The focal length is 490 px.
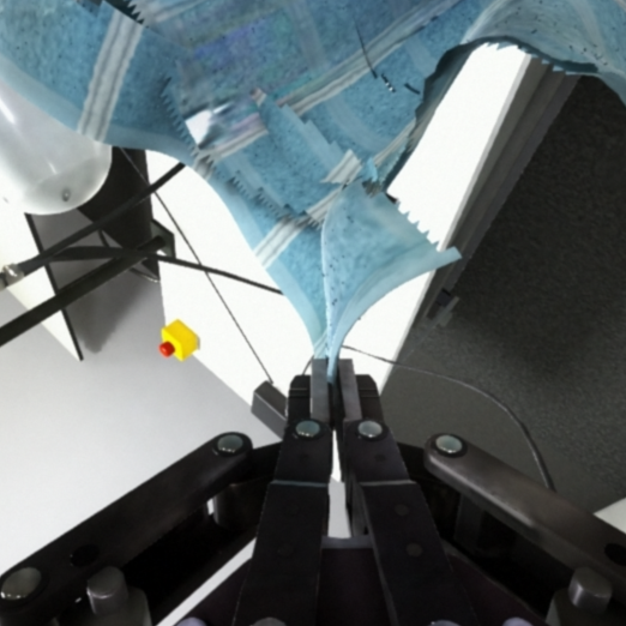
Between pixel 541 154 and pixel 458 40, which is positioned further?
pixel 541 154

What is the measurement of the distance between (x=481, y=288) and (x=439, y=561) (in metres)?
1.60

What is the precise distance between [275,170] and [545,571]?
0.18m

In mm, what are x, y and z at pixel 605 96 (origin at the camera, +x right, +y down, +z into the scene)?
(636, -471, 1093)

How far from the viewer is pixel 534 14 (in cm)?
14.6

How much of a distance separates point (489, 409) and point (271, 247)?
1828mm

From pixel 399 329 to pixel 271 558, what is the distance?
0.73 metres

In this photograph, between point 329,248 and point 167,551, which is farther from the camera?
point 329,248

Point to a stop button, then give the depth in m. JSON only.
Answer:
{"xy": [179, 332], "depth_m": 1.344}

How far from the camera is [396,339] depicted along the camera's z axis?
81.6 centimetres

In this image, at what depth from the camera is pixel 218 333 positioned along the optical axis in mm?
1261

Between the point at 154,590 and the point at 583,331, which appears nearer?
the point at 154,590

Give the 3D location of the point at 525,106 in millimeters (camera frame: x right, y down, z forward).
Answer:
(399, -388, 941)

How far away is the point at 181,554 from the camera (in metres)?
0.11

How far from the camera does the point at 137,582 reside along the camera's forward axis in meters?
0.10

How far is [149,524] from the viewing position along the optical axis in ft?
0.31

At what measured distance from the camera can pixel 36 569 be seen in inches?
3.34

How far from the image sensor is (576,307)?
55.57 inches
